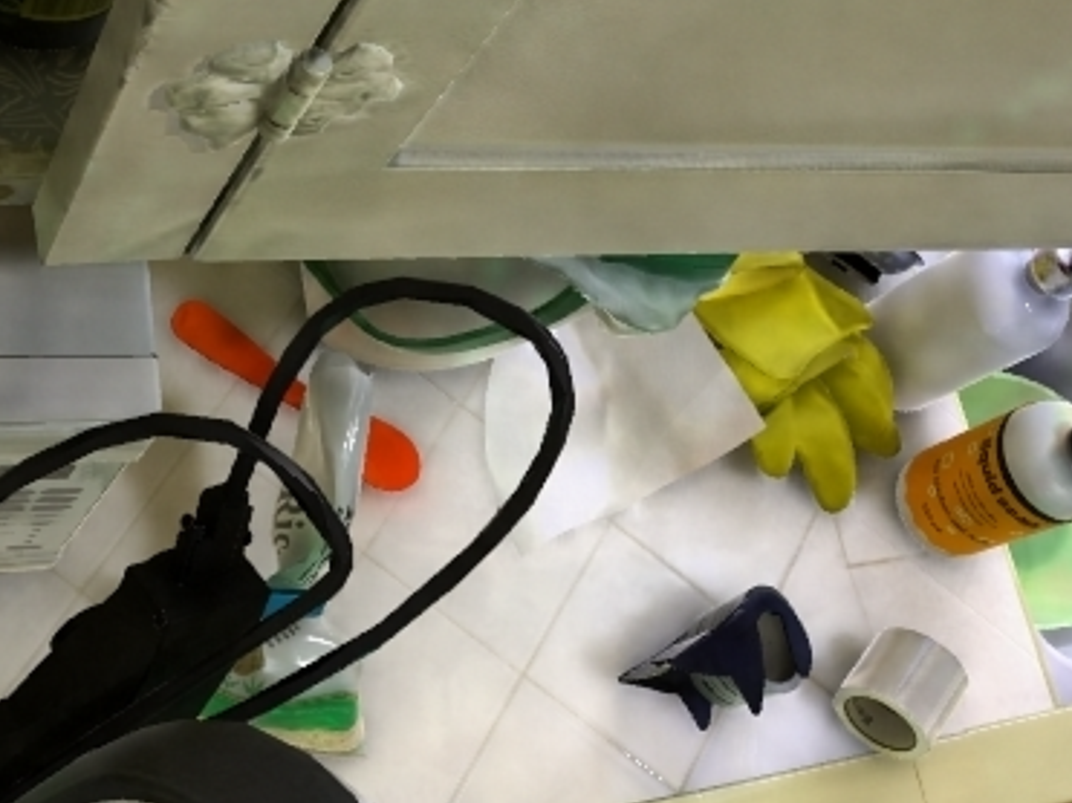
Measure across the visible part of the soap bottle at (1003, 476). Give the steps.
Physical span ≈ 6.7 cm
Endpoints: (979, 424), (1029, 533)
Span in pixels = √((1029 − 979)² + (533 − 424)²) = 120 px
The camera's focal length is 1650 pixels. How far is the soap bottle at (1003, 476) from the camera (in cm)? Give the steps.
Distance from the camera = focal length × physical span / span in pixels = 1650 × 6.7 / 120 = 92.1 cm
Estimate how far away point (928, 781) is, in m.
0.95
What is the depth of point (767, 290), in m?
1.00
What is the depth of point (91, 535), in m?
0.84
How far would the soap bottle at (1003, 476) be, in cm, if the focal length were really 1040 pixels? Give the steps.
Distance from the camera = focal length × physical span / span in pixels = 1040 × 6.7 / 120 = 58.1 cm
